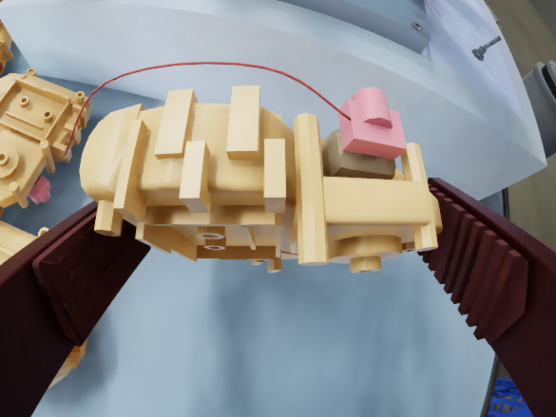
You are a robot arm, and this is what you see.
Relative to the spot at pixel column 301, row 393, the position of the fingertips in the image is higher.
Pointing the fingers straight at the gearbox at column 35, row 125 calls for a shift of 4.8 inches left and 1.2 inches up.
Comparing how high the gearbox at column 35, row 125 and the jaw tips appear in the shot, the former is higher.
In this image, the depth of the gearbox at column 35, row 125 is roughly 4.0 inches.
